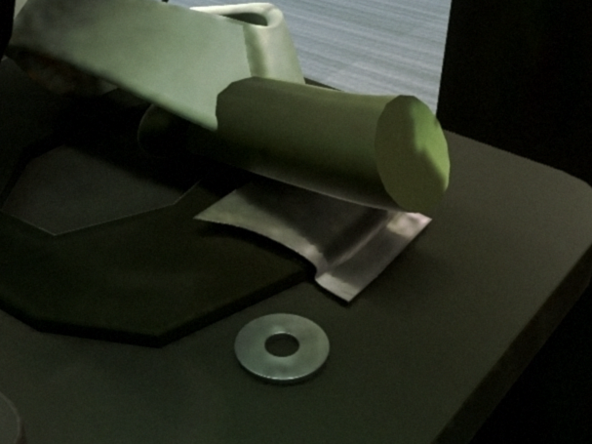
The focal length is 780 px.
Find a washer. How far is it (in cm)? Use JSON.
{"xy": [262, 326], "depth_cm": 16.3}
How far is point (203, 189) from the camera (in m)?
0.205
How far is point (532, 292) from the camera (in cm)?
17.7
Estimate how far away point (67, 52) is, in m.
0.211
